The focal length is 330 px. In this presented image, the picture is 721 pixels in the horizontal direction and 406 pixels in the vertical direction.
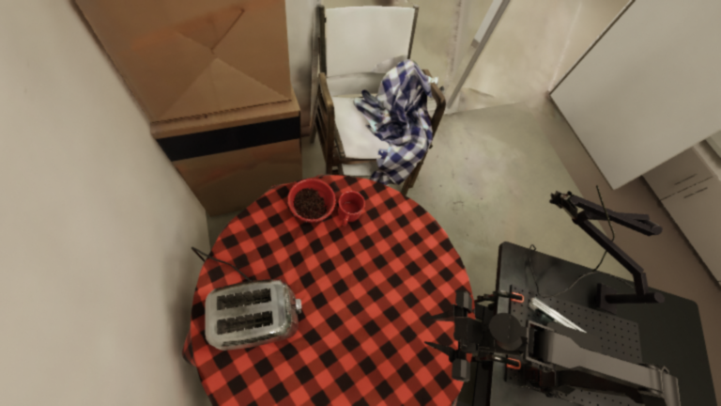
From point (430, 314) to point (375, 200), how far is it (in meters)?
0.44

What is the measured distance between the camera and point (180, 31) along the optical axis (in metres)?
0.97

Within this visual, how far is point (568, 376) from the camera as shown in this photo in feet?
2.79

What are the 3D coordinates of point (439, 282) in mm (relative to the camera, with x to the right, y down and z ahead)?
(275, 275, 1152)

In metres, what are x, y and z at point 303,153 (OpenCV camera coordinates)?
(-0.371, -0.322, 2.167)

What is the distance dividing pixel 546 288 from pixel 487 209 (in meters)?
1.08

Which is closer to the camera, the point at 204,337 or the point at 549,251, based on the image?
the point at 204,337

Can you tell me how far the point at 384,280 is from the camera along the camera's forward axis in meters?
1.13

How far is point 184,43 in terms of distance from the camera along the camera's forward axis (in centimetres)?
100.6

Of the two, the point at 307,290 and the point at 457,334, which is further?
the point at 307,290

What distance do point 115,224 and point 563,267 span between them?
141.0cm

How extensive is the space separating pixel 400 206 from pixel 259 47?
0.74 metres

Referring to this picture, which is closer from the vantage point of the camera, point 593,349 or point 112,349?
point 112,349

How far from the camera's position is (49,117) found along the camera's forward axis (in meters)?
0.64

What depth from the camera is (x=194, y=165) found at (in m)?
1.46

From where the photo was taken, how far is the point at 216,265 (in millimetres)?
1067

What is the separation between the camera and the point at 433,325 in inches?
42.74
